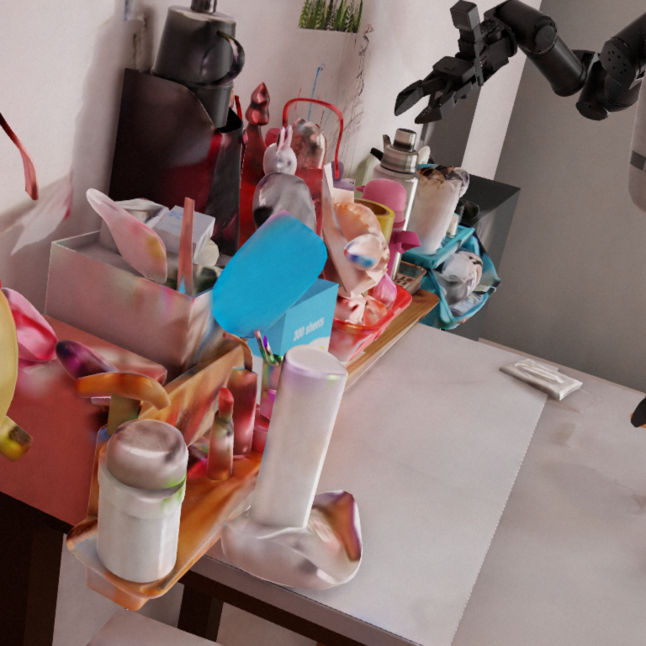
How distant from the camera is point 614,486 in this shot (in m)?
1.247

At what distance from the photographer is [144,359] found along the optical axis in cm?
98.5

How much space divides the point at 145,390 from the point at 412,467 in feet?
1.533

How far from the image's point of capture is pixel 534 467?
49.37 inches

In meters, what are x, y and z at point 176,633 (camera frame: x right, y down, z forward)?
(-0.144, 0.305, 0.919)

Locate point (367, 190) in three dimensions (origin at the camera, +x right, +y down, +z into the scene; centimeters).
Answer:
(7.5, -22.6, 160.0)

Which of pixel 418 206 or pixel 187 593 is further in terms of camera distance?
pixel 418 206

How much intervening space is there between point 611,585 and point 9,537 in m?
0.691

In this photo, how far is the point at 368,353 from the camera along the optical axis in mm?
1470

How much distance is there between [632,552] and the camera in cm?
110.9

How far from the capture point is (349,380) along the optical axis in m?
1.365

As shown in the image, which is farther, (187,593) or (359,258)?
(187,593)

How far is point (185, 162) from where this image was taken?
1.117m

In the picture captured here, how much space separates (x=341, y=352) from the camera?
1278 millimetres

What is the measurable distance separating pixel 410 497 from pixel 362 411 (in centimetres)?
20.6

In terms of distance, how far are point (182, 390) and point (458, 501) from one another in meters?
0.379

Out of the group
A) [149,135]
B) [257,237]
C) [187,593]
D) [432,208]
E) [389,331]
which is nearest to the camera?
[257,237]
